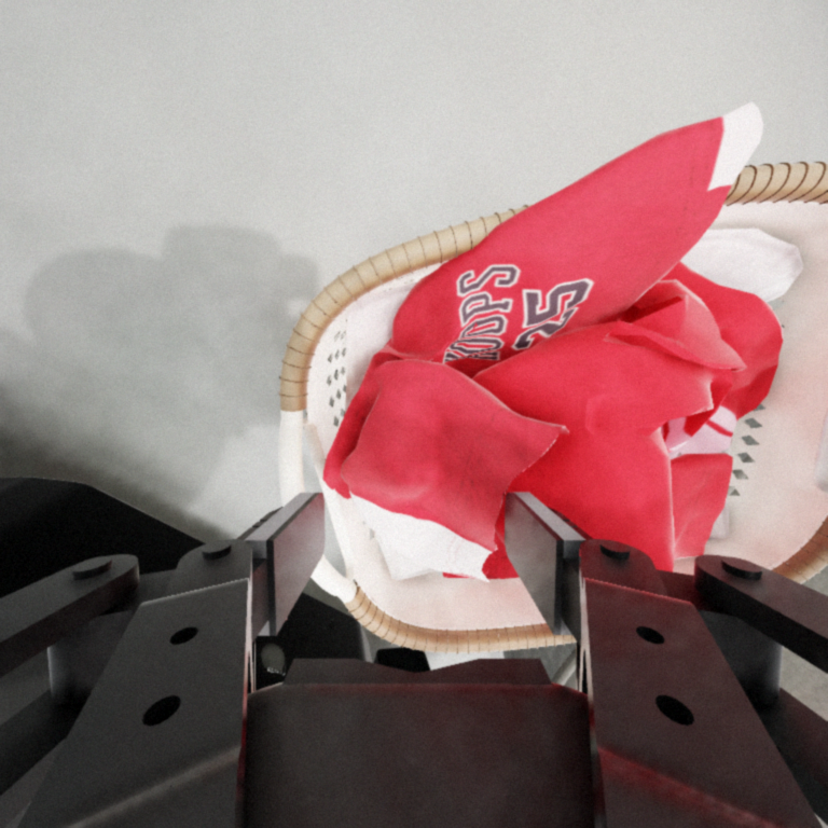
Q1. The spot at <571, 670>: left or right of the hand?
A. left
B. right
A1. B

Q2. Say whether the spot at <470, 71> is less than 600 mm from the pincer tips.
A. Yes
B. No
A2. A

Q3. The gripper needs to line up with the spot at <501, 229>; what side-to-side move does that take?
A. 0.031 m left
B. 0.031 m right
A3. B

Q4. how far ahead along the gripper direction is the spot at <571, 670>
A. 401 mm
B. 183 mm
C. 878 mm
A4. B

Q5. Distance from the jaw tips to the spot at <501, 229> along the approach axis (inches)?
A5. 0.6 in.

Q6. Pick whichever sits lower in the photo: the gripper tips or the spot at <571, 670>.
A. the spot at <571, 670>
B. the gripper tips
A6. A

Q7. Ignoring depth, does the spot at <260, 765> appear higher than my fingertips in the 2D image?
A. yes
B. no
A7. B

